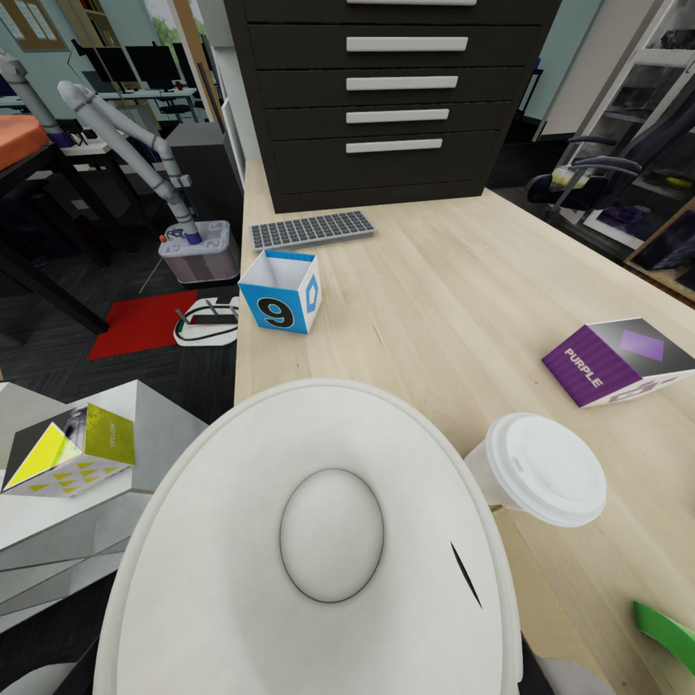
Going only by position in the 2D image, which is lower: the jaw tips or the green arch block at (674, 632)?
the green arch block at (674, 632)
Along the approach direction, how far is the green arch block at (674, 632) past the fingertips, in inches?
2.7
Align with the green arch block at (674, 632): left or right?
right
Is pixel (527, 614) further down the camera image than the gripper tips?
yes
